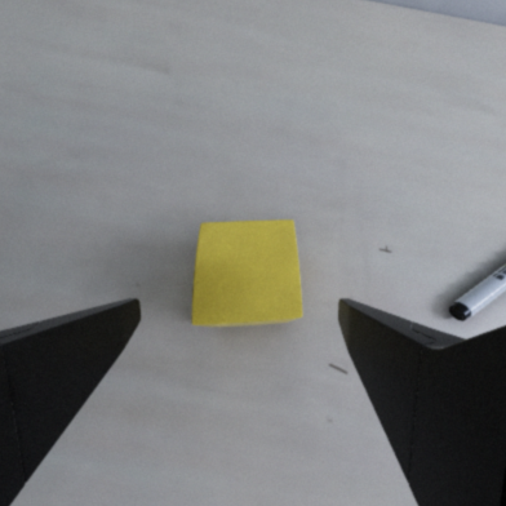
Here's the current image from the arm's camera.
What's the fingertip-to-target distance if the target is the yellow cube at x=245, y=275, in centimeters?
From the fingertips, the distance to the yellow cube at x=245, y=275 comes to 3.6 centimeters.

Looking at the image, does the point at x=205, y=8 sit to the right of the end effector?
no

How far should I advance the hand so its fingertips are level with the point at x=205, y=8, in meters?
The along-axis distance from the fingertips to the point at x=205, y=8 works out to 0.260 meters.

